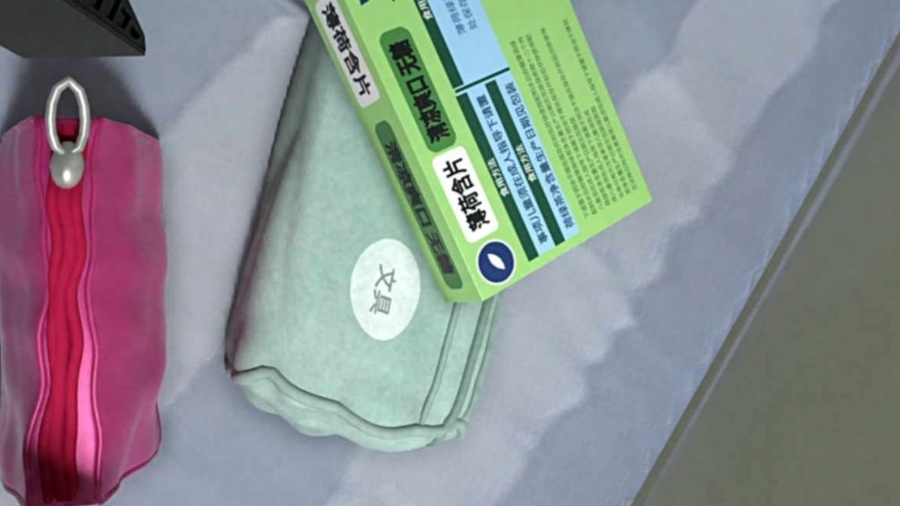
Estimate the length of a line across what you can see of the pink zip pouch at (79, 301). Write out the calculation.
True span ≈ 9.7 cm
Edge pixels: (79, 84), (79, 505)
Span in the image = 505 - 84 = 421 px
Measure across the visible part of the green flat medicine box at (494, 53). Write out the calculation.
True span ≈ 7.8 cm
Edge pixels: (358, 116), (575, 16)
Span in the image = sqrt((575 - 358)^2 + (116 - 16)^2) = 239 px
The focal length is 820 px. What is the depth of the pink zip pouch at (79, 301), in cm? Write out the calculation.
Distance = focal length * true span / span in the image = 820 * 9.7 / 421 = 18.9 cm
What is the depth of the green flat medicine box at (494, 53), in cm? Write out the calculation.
Distance = focal length * true span / span in the image = 820 * 7.8 / 239 = 26.8 cm
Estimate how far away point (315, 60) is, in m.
0.26
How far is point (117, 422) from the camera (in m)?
0.20
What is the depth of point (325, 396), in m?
0.24
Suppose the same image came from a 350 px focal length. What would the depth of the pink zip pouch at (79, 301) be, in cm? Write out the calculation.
Distance = focal length * true span / span in the image = 350 * 9.7 / 421 = 8.1 cm
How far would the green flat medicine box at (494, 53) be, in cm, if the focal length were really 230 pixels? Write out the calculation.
Distance = focal length * true span / span in the image = 230 * 7.8 / 239 = 7.5 cm
